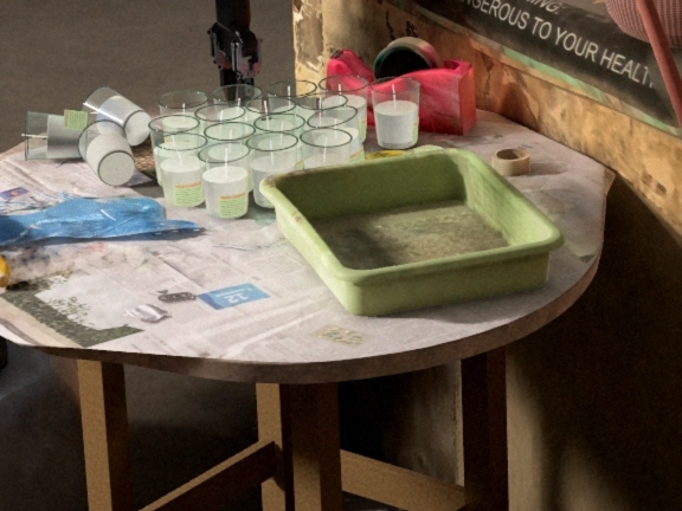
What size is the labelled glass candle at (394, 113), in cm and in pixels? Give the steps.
True size ~ 10.3 cm
Opposite edges: (394, 77), (394, 148)
Size in the image = 148 - 77 = 71 px
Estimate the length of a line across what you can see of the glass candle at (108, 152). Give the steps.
True size ~ 6.5 cm
Opposite edges: (90, 167), (126, 138)
Size in the image = sqrt((126 - 90)**2 + (167 - 138)**2) = 46 px
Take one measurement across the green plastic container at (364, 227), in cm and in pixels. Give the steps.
True size ~ 31.0 cm
Opposite edges: (297, 248), (540, 211)
Size in the image = sqrt((540 - 297)**2 + (248 - 211)**2) = 246 px
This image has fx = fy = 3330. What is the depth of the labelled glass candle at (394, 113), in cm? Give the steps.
Distance = focal length * true size / size in the image = 3330 * 10.3 / 71 = 483.1 cm
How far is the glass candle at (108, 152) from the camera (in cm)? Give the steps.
Distance = focal length * true size / size in the image = 3330 * 6.5 / 46 = 470.5 cm
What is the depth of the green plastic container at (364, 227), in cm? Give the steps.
Distance = focal length * true size / size in the image = 3330 * 31.0 / 246 = 419.6 cm
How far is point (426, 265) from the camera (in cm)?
401.3
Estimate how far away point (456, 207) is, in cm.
434.4
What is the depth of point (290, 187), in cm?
431.3
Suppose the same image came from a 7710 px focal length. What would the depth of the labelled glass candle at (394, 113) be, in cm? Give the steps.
Distance = focal length * true size / size in the image = 7710 * 10.3 / 71 = 1118.5 cm
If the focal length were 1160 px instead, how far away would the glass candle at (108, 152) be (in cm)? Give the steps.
Distance = focal length * true size / size in the image = 1160 * 6.5 / 46 = 163.9 cm
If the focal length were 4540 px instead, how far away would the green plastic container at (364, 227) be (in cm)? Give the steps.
Distance = focal length * true size / size in the image = 4540 * 31.0 / 246 = 572.1 cm
